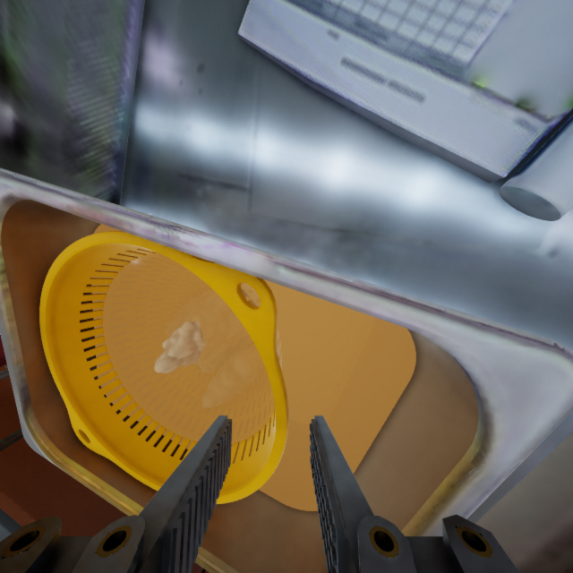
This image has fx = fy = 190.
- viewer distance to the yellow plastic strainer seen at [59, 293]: 0.160m
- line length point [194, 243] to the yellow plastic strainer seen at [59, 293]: 0.165m
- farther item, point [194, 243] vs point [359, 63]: point [359, 63]
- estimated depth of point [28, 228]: 0.143m
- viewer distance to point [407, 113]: 0.157m
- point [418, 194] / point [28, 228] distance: 0.317m
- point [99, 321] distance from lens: 0.199m
